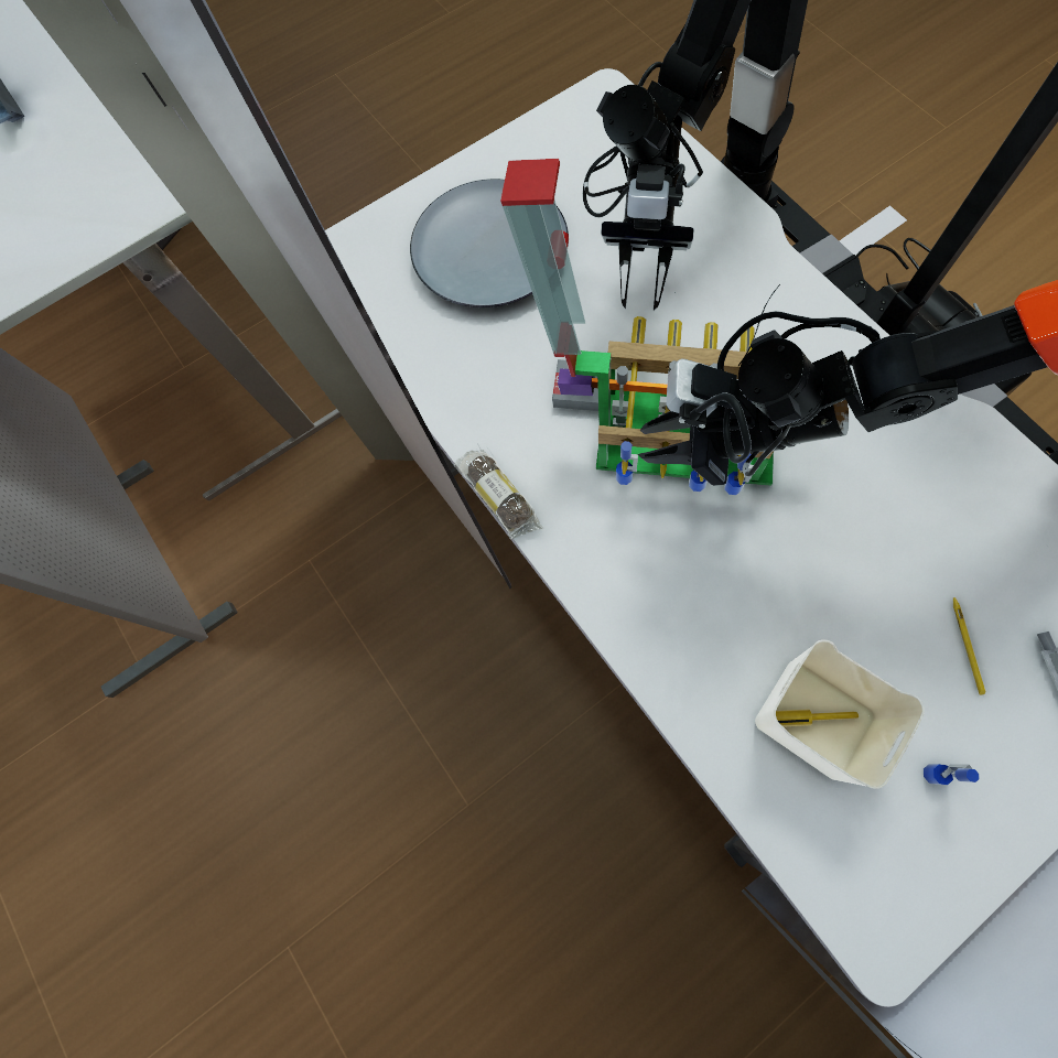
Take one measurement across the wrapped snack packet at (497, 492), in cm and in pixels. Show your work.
Physical size ≈ 12.8 cm
Edges: (467, 452), (528, 532)
Size in the image = √((528 − 467)² + (532 − 452)²) = 101 px
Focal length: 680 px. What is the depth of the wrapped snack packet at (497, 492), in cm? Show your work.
Distance from the camera = focal length × physical size / size in the image = 680 × 12.8 / 101 = 86.2 cm
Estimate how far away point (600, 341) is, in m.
0.927
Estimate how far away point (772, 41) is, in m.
0.829
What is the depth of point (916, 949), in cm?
68.2
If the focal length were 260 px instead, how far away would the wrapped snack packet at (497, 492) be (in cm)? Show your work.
Distance from the camera = focal length × physical size / size in the image = 260 × 12.8 / 101 = 33.0 cm
